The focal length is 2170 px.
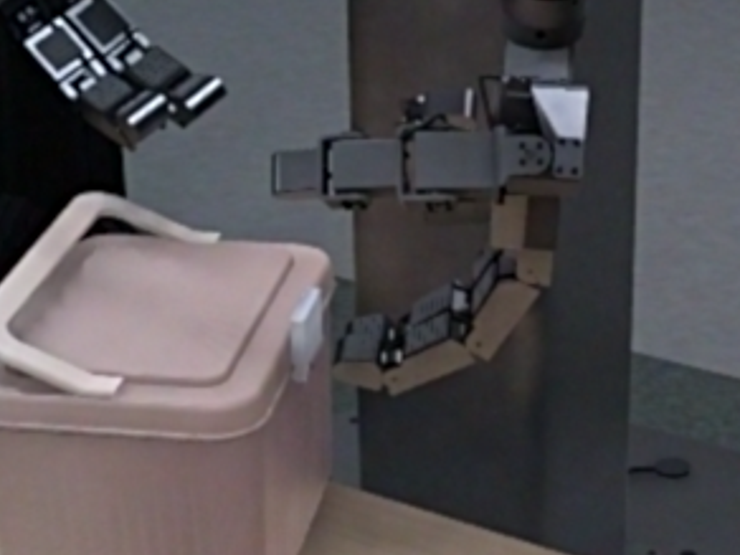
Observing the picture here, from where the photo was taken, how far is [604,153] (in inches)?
52.45

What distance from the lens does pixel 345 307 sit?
2.955 m

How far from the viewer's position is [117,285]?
47.08 inches

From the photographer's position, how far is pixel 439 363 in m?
1.138

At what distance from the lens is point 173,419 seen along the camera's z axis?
3.533 ft

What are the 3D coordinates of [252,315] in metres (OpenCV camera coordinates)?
(-0.062, 0.020, 1.156)

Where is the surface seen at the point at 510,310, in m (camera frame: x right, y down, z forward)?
(0.072, 0.017, 1.112)

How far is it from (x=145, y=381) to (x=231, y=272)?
13.3cm

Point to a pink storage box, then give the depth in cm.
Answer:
(140, 525), 110.6 cm

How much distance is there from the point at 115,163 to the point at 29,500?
4.646ft

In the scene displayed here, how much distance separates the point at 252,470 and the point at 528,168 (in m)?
0.217

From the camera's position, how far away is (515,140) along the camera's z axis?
3.305ft

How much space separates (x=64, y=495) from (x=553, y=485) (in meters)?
0.378

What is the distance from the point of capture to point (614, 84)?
1325 mm

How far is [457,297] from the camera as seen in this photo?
3.815 feet
